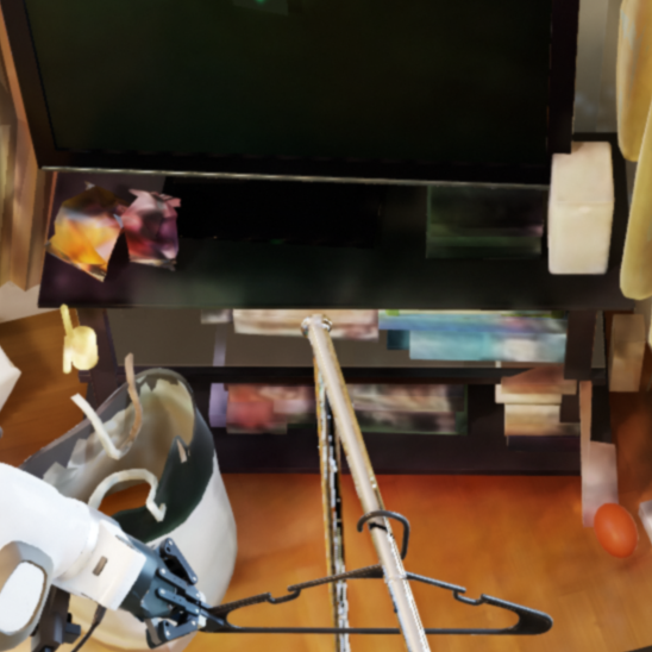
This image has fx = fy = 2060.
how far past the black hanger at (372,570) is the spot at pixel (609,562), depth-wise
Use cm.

179cm

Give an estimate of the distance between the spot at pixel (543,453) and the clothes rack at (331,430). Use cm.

179cm

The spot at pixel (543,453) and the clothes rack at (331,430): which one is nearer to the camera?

the clothes rack at (331,430)

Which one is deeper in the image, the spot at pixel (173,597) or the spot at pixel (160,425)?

the spot at pixel (160,425)

